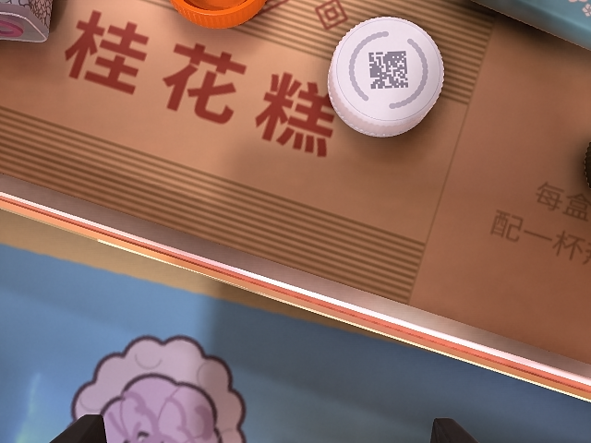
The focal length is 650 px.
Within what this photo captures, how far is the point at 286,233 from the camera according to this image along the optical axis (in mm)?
176

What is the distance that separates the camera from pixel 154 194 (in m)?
0.18

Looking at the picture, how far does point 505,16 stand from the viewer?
18.2 centimetres

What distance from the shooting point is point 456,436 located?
97mm

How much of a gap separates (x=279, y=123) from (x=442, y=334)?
0.236 feet

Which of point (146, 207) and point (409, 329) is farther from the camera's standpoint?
point (146, 207)

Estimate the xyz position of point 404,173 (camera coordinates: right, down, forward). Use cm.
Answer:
(3.0, -1.3, 17.8)

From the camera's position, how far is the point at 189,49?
0.590ft

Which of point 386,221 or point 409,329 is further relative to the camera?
point 386,221

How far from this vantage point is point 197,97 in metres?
0.18

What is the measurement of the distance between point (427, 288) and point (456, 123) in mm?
47

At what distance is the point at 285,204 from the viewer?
0.579ft

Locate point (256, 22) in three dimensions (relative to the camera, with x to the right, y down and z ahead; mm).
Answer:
(-11, -56, 181)

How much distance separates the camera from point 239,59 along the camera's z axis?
18.0 cm

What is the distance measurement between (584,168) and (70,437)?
14.8 cm

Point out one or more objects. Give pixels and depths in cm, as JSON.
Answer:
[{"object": "white bottle cap", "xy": [374, 91], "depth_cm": 16.7}]
